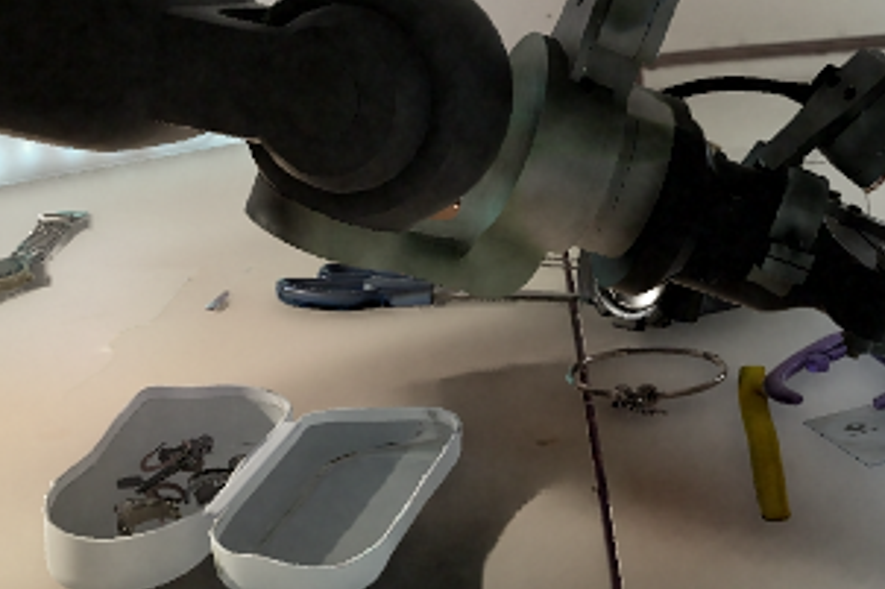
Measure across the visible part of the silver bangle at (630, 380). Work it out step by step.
Actual size: about 6.3 cm
Edges: (568, 380), (723, 380)
Size in the image = 723 - 568 = 155 px
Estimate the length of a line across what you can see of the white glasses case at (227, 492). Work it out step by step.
Actual size: about 13.7 cm
Edges: (53, 483), (424, 503)
Size in the image = sqrt((424 - 53)^2 + (503 - 483)^2) = 372 px
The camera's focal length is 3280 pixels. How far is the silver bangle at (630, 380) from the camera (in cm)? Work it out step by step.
Distance = focal length * actual size / size in the image = 3280 * 6.3 / 155 = 133.3 cm
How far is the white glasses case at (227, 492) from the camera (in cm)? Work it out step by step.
Distance = focal length * actual size / size in the image = 3280 * 13.7 / 372 = 120.8 cm
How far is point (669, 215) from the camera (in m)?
1.15
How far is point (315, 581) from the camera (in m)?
1.14
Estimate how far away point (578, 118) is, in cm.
114.3
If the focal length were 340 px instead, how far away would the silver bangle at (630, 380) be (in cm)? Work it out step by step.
Distance = focal length * actual size / size in the image = 340 * 6.3 / 155 = 13.8 cm
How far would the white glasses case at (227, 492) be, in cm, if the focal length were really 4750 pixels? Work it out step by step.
Distance = focal length * actual size / size in the image = 4750 * 13.7 / 372 = 174.9 cm
